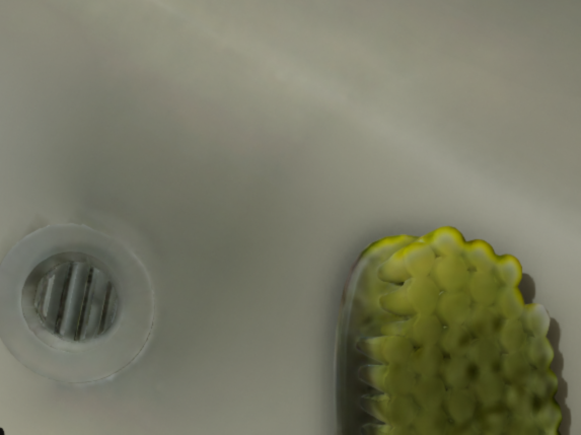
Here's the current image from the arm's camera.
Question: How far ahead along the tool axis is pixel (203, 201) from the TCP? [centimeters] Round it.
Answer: 15

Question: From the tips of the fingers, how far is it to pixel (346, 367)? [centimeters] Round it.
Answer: 14

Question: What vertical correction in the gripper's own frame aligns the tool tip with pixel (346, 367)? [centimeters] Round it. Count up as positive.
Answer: -7

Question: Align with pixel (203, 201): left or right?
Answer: left

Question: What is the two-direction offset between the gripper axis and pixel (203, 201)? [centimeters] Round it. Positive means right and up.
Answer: -3, -3

